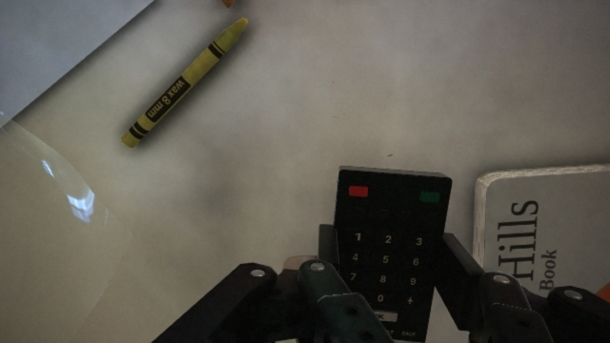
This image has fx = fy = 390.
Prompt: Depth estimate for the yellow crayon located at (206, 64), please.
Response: 19.3 centimetres.

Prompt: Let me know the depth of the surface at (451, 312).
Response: 14.1 centimetres.

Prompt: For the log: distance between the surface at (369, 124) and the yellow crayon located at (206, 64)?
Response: 8.9 centimetres.

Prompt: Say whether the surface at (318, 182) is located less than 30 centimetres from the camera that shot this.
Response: Yes.

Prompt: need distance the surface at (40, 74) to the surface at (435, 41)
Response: 20.4 centimetres.

